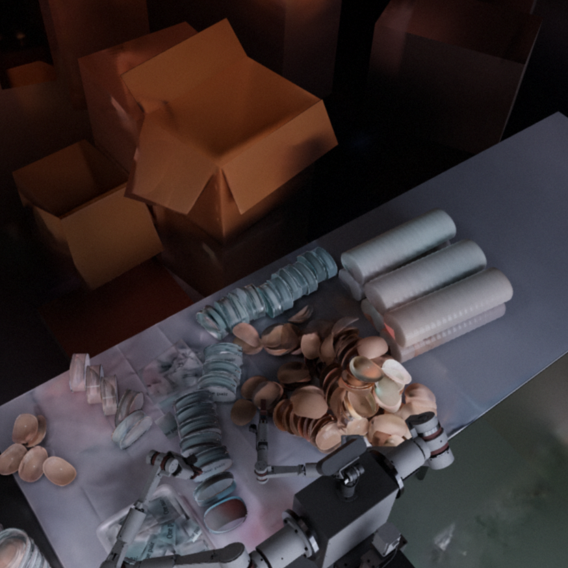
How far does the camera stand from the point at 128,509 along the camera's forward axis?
2.611 m

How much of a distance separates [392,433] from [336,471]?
0.873 m

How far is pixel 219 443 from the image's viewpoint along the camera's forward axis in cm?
281.7

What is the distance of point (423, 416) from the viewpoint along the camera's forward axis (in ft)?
7.848

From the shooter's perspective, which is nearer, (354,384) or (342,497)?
(342,497)

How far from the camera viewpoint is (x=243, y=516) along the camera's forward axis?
2.723m

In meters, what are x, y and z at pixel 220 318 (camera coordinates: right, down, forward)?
(-0.270, 0.147, 3.163)

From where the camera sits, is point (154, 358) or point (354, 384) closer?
point (354, 384)

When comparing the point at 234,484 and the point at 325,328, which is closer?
the point at 234,484

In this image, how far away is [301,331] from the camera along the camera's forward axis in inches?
122.02

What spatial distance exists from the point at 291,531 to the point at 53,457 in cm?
111.7

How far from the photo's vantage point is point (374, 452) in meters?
2.290

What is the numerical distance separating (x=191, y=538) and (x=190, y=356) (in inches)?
32.69

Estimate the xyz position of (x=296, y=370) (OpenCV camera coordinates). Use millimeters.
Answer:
(49, 353, 3024)

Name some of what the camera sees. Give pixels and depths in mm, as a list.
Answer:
- clear case [232,505]: 2743 mm

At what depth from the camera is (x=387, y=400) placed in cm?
287.9

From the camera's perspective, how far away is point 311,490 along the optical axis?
2170 millimetres

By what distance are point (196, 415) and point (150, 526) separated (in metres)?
0.467
